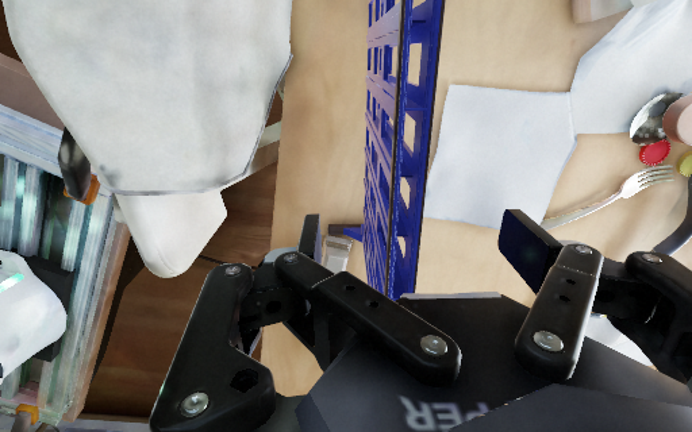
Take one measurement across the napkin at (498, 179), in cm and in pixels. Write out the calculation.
Real span: about 16.3 cm
Edges: (490, 228), (514, 90)
Apparent span = sqrt((514 - 490)^2 + (228 - 90)^2) = 140 px
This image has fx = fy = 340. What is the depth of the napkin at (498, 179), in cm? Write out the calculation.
Distance = focal length * real span / apparent span = 340 * 16.3 / 140 = 39.6 cm
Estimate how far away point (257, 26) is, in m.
0.30
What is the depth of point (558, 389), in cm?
4.3
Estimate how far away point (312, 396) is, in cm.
7.1
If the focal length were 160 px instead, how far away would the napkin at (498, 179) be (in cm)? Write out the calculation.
Distance = focal length * real span / apparent span = 160 * 16.3 / 140 = 18.6 cm
